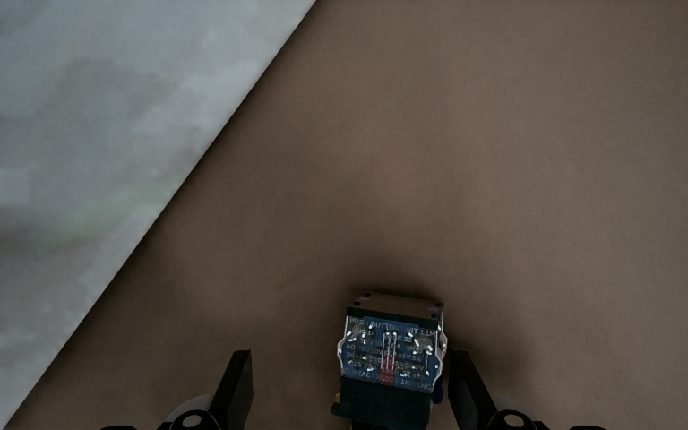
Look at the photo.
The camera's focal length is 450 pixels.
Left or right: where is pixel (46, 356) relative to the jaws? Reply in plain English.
I'd say left.
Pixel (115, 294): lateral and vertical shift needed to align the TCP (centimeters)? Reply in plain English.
Move 11.9 centimeters to the left and 0.5 centimeters up.
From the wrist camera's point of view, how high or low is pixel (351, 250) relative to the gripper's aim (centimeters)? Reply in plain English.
I'd say 3.9 centimeters up.
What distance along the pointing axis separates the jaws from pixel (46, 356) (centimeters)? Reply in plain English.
3.4 centimeters forward.
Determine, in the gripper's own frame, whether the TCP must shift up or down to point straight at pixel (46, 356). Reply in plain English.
In the tool frame, pointing straight at pixel (46, 356) requires the gripper to move down.
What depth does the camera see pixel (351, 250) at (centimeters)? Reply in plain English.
Pixel (351, 250) sits about 19.0 centimeters away.
